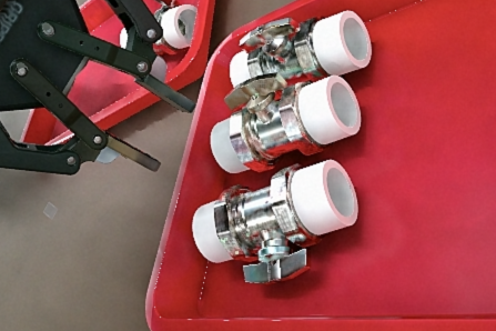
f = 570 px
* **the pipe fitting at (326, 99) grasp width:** 0.055 metres
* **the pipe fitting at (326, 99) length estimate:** 0.107 metres
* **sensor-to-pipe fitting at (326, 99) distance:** 0.355 metres
